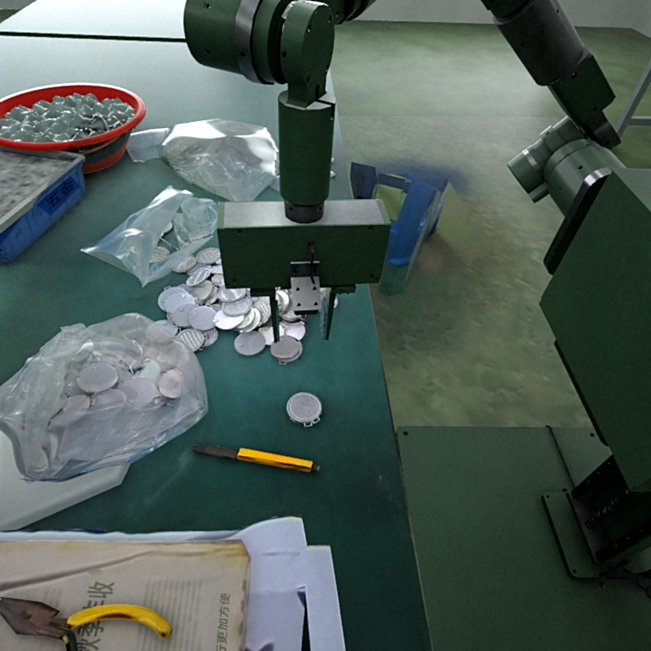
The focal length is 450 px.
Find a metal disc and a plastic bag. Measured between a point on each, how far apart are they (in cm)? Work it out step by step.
Metal disc: pixel (298, 405), depth: about 53.7 cm
Plastic bag: pixel (201, 156), depth: about 87.1 cm
Gap across the image: about 47.4 cm
Depth gap = 87.1 - 53.7 = 33.4 cm
Distance = sqrt(gap across the image^2 + depth gap^2) = sqrt(47.4^2 + 33.4^2) = 58.0 cm
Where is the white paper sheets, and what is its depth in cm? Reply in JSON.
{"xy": [307, 569], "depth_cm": 33.1}
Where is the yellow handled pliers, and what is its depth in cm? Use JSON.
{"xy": [41, 617], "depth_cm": 30.3}
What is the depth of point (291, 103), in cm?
32.5
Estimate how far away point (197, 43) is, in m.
0.317
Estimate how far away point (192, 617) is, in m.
0.314
